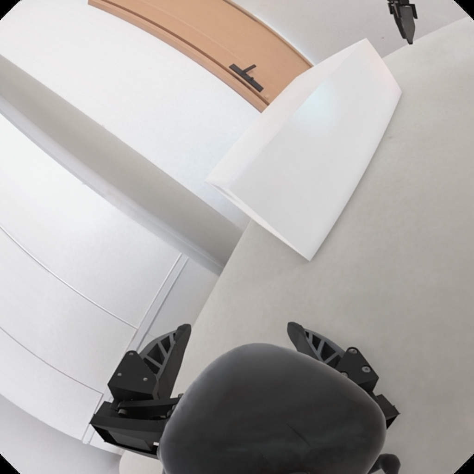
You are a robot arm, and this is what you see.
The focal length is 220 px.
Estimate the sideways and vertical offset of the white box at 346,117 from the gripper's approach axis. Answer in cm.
13.3 cm to the right, 21.2 cm up
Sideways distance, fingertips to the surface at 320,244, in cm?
9.6 cm to the right
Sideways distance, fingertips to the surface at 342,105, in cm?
12.8 cm to the right
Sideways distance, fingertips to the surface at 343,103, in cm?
13.0 cm to the right
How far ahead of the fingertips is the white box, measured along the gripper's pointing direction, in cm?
around 9.4 cm
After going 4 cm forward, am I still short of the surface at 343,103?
yep
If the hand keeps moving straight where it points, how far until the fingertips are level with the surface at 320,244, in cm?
around 9.2 cm
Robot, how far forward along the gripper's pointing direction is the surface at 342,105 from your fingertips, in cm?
around 9.2 cm
